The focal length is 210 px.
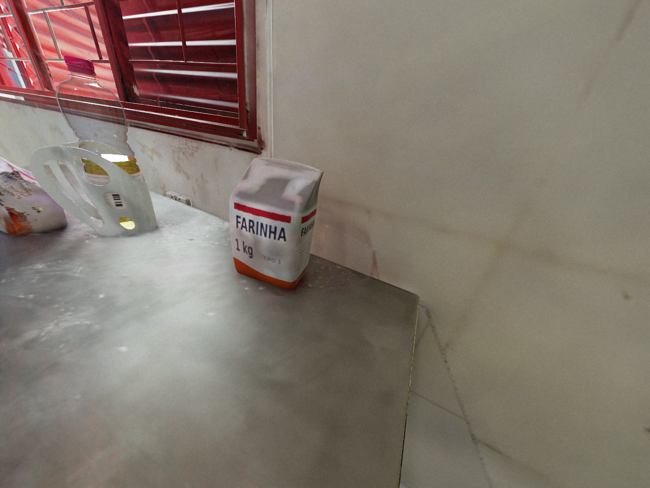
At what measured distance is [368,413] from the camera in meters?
0.197

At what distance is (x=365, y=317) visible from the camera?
11.81 inches

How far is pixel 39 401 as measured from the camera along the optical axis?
6.74 inches

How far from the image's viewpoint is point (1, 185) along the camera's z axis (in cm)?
31.5

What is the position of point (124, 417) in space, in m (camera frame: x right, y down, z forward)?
(-0.160, 0.138, 0.170)

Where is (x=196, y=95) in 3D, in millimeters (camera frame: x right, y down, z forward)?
(-369, -428, 613)

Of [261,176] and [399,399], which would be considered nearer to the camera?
[399,399]

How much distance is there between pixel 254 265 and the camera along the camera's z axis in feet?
1.046

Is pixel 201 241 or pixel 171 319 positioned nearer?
pixel 171 319

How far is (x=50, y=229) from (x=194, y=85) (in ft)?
1.585

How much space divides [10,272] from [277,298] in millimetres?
349

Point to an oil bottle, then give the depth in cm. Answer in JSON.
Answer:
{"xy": [92, 101], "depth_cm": 30.2}

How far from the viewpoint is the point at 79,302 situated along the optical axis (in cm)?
25.6

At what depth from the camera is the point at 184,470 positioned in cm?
15.0

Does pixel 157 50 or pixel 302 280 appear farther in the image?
pixel 157 50

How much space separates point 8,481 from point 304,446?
0.189 meters

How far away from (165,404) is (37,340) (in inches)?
6.22

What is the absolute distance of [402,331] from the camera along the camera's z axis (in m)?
0.288
